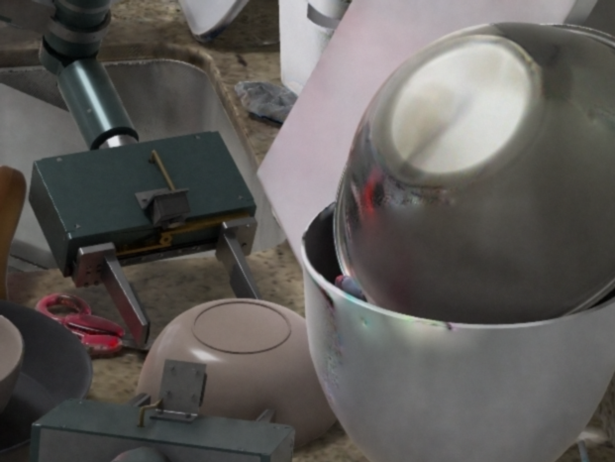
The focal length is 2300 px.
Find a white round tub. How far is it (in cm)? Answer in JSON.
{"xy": [413, 387], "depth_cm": 143.5}
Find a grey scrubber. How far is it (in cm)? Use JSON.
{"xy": [262, 94], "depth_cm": 209.3}
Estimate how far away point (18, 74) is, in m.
2.21
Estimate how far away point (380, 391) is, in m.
1.45
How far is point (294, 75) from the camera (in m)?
2.11
